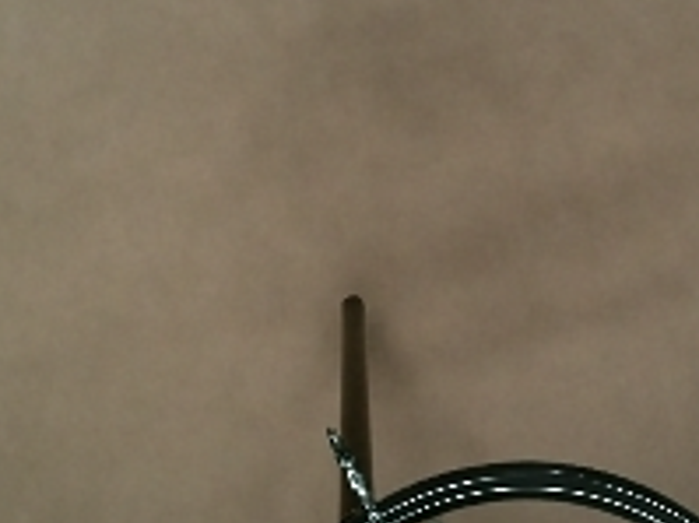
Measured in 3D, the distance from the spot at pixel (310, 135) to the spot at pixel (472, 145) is 3.7 cm.
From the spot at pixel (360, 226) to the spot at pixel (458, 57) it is 4.5 cm.
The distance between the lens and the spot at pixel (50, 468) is 32.8 cm.
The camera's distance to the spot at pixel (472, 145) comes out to 31.9 cm.
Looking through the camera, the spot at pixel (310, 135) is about 32.2 cm away.
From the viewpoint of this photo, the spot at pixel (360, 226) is 32.2 cm away.
